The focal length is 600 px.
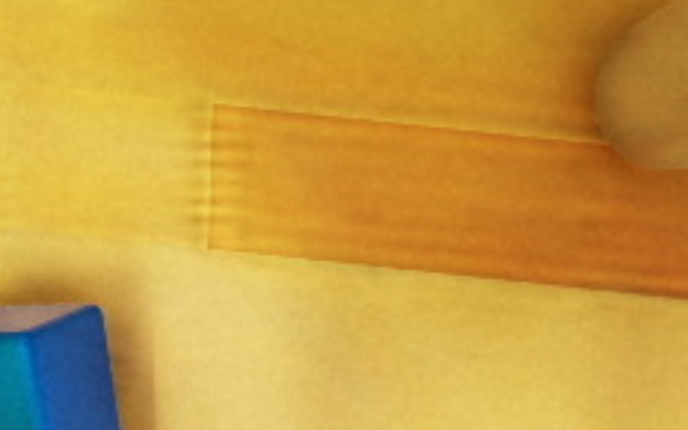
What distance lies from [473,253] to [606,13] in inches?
2.04

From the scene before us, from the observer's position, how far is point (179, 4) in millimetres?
129

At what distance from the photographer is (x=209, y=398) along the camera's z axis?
5.27 inches

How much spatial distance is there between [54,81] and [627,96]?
109 mm

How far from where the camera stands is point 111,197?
0.436 ft

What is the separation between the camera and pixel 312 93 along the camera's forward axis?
5.00 inches

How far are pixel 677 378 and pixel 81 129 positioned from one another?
0.14m

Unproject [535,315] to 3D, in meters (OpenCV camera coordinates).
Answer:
(0.041, 0.022, 0.125)

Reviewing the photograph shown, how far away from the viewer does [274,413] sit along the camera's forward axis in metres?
0.13

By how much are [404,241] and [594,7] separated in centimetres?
5.7

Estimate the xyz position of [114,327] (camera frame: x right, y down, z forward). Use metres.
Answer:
(-0.050, 0.026, 0.135)

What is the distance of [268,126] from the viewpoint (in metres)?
0.13

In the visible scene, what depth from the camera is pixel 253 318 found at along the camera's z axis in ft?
0.43

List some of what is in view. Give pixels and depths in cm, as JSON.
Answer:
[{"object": "blue rectangular block", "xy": [28, 425], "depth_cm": 10.7}]

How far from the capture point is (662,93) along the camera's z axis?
0.293 ft
